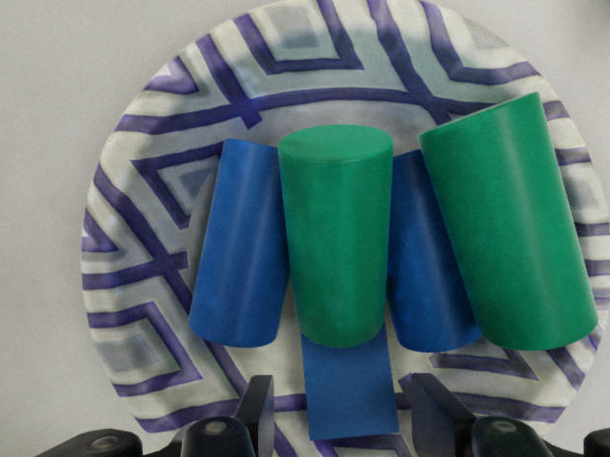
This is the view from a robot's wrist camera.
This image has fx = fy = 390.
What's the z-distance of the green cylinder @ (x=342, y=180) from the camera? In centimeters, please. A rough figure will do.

9

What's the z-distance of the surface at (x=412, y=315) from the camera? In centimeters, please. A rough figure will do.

12

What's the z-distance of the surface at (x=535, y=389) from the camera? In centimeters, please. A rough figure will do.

11

